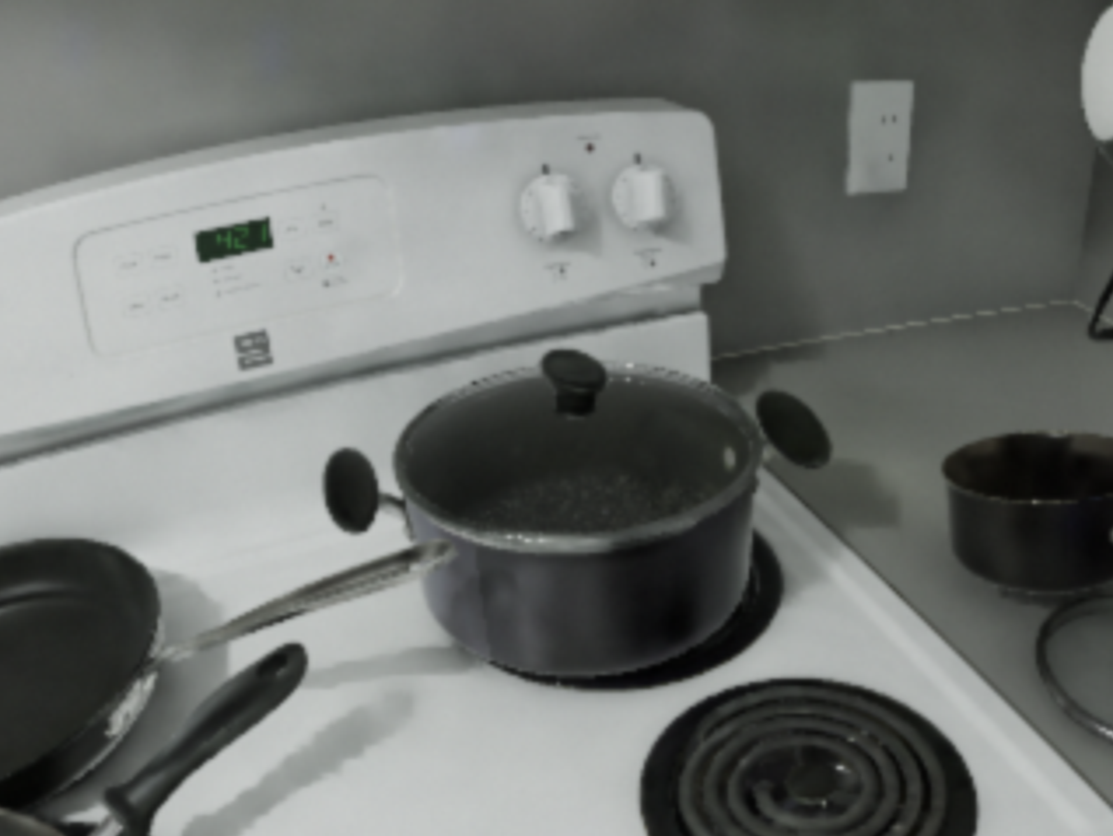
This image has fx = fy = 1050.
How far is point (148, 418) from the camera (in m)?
0.714
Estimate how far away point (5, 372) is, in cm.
62.3
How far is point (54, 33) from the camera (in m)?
0.618
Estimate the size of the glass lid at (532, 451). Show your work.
Physical span ≈ 22.7 cm
Endpoints: (392, 451), (762, 451)
Span in the image = 762 - 392 = 370 px
